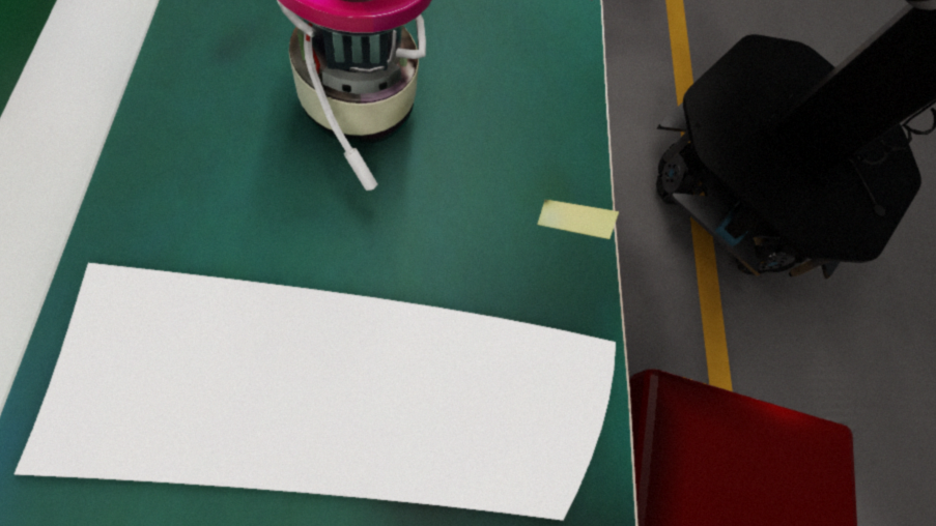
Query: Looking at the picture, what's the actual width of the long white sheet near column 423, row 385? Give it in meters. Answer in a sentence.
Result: Side to side, the width of the long white sheet is about 0.095 m.
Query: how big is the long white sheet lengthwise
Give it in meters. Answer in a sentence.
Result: At full length, the long white sheet measures close to 0.255 m.
